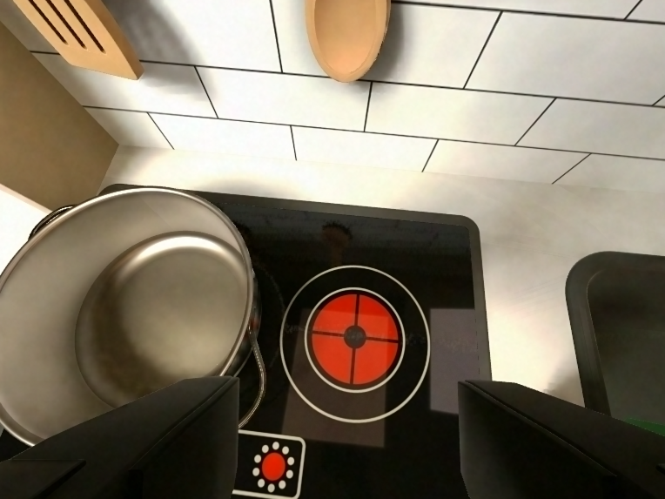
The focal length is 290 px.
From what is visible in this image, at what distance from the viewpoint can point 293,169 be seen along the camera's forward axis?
0.729 ft

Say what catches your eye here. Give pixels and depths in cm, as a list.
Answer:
- wooden spatula [95, 32]: 11.7 cm

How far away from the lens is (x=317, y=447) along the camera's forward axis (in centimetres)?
15.4

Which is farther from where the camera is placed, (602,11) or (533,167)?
(533,167)

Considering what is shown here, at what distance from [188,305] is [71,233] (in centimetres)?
7.0

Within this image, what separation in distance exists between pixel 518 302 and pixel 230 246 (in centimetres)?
19.1

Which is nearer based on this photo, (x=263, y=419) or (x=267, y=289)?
(x=263, y=419)

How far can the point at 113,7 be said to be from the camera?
134mm

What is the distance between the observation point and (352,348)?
17.2cm

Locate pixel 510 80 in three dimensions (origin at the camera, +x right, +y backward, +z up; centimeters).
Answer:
(9.1, -14.7, 8.6)

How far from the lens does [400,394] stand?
0.164 m

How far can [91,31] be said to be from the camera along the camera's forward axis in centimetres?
11.7

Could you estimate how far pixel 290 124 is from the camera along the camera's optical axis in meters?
0.191

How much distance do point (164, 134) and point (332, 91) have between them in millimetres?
133

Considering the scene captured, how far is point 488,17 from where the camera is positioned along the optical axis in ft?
0.401

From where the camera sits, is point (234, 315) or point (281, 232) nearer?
point (234, 315)

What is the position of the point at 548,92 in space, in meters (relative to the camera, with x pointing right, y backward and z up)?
(0.113, -0.151, 0.082)

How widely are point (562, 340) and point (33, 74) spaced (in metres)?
0.351
